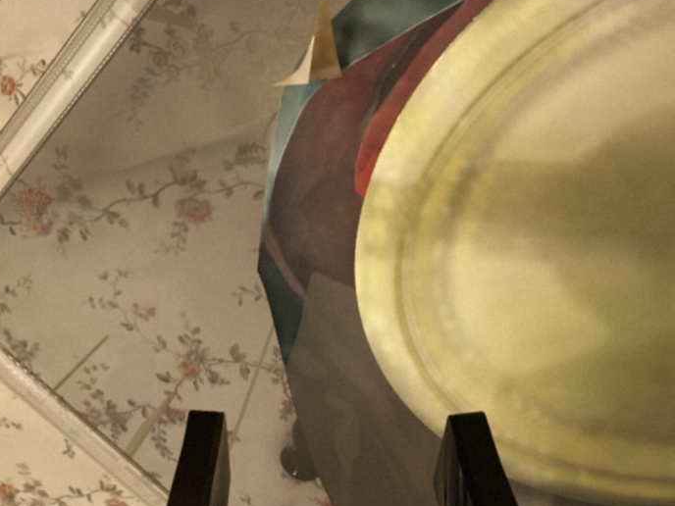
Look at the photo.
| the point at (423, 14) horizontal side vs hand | right |
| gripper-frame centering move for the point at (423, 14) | right 3 cm / up 7 cm |
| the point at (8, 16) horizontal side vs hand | left |
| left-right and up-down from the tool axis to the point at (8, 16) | left 21 cm / up 4 cm |
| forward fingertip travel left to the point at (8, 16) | 33 cm |
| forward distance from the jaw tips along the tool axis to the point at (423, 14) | 11 cm |
